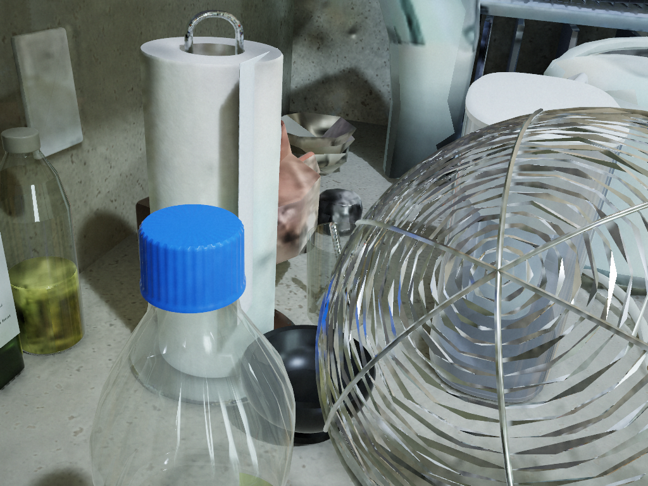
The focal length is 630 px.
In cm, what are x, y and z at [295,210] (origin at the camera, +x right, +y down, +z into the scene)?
(-2.7, -3.1, 59.9)

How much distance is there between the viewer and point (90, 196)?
70.1 centimetres

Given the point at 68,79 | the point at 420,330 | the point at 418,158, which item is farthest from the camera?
the point at 418,158

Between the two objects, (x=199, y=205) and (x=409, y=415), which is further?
(x=409, y=415)

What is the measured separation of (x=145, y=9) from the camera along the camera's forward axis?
2.418 feet

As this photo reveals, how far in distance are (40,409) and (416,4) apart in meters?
0.672

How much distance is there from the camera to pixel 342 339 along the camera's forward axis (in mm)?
199

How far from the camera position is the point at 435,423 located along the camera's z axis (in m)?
0.536

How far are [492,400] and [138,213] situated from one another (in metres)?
0.416

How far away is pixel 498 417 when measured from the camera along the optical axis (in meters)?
0.548

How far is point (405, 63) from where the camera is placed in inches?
36.01

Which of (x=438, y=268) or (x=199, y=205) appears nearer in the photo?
(x=199, y=205)

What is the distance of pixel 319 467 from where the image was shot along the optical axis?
48.4 centimetres

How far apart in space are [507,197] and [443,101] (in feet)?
2.552

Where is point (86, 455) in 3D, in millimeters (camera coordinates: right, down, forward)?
(-180, 161, 478)

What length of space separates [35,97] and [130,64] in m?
0.172

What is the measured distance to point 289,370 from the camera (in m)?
0.545
